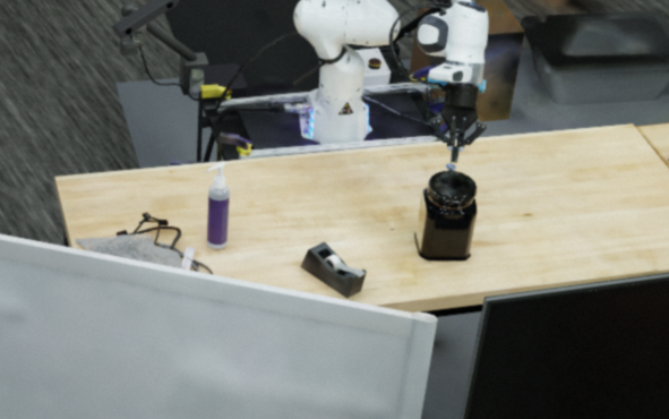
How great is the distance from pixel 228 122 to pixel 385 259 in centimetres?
71.8

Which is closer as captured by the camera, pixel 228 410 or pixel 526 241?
pixel 228 410

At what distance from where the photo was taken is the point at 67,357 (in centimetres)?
280.0

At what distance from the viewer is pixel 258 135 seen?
3.811 meters

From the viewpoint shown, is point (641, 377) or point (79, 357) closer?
point (641, 377)

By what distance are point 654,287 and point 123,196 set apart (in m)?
1.602

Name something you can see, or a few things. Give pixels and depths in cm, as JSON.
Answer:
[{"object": "black square jar", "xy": [452, 197], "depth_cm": 330.0}, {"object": "black tape dispenser", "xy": [350, 279], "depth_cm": 322.9}, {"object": "purple pump bottle", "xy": [217, 207], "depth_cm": 329.4}]

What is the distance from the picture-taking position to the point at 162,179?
3.565m

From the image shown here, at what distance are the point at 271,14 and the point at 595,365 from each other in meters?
2.272

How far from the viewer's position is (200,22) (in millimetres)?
4272

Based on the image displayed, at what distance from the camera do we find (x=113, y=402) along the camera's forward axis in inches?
111.86

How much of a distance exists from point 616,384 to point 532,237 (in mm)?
1183

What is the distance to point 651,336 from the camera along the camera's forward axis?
2.292 m

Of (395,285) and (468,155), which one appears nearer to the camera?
(395,285)

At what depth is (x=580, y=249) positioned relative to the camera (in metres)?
3.476

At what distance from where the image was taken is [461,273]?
11.044 ft

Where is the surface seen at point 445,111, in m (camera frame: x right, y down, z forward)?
(0.251, -0.221, 3.397)

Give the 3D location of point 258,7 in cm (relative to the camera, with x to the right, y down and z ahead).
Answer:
(-22.0, -58.7, 436.3)
